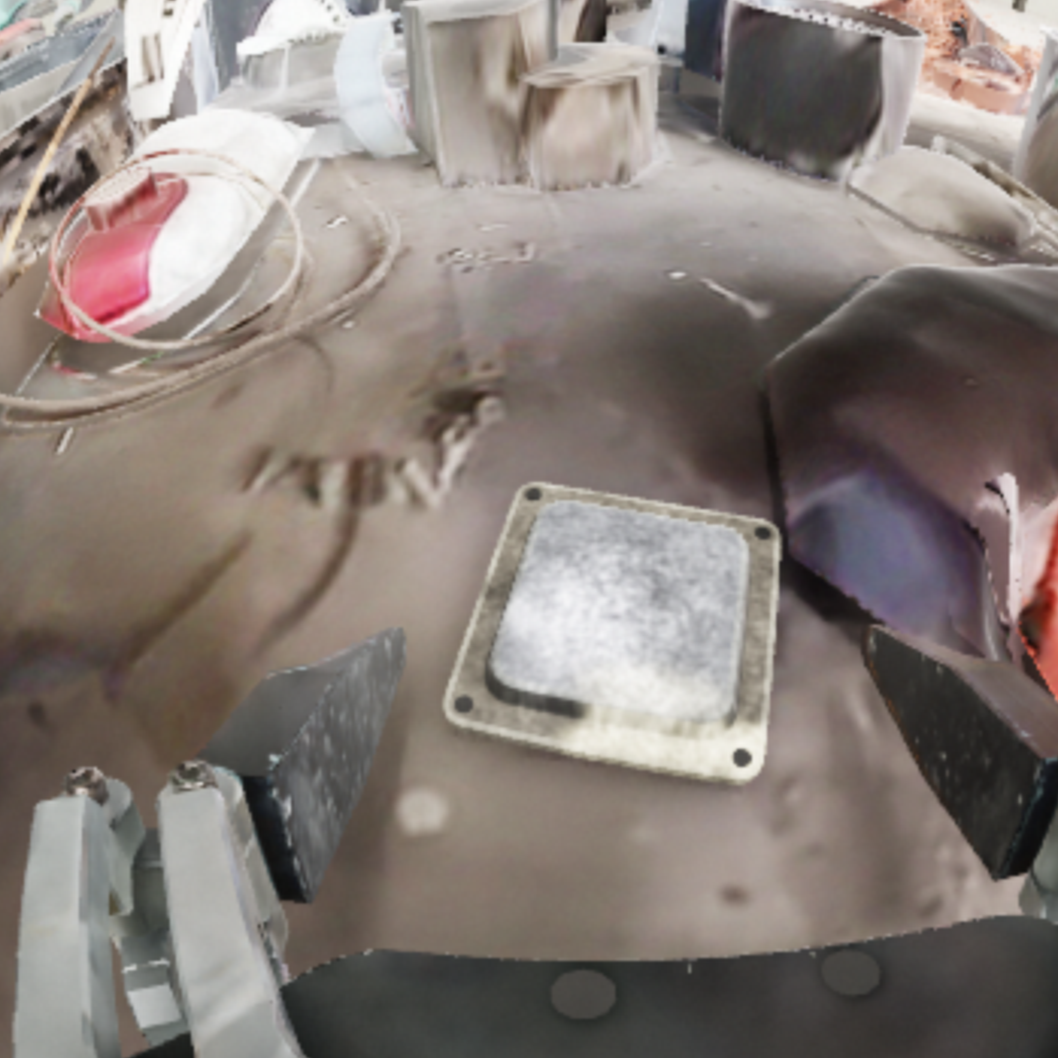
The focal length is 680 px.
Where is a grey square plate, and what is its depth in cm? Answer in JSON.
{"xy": [641, 647], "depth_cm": 13.4}
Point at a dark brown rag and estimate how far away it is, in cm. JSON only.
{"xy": [998, 377], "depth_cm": 15.9}
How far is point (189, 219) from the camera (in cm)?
20.8
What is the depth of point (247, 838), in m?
0.061
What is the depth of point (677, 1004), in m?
0.039
